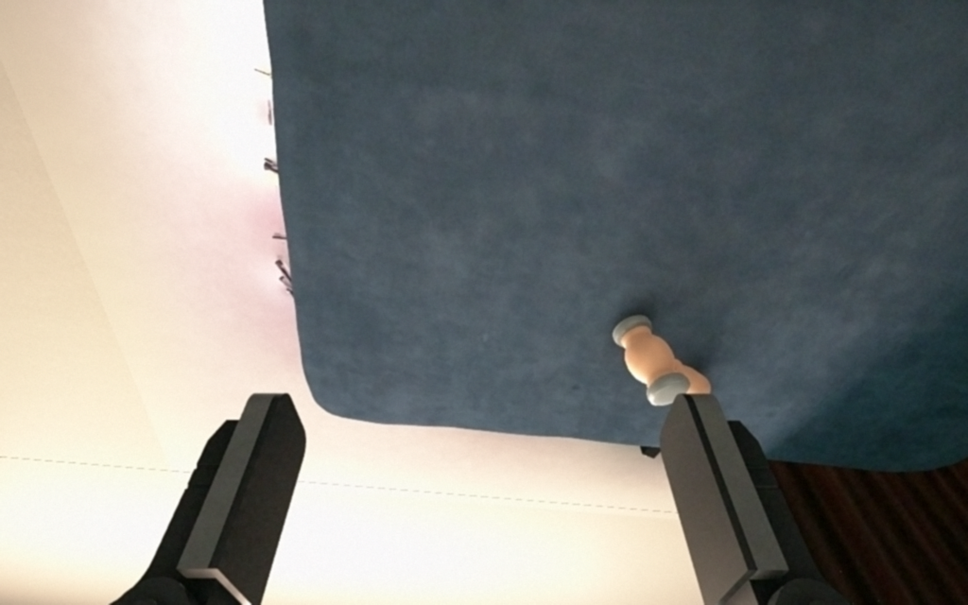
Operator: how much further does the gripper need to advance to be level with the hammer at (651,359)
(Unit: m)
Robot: 0.179 m
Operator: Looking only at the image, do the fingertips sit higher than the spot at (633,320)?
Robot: no
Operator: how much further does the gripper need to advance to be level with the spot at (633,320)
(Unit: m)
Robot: 0.217 m
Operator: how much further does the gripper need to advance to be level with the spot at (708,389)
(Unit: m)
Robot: 0.203 m
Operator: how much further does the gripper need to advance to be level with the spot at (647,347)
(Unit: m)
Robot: 0.188 m
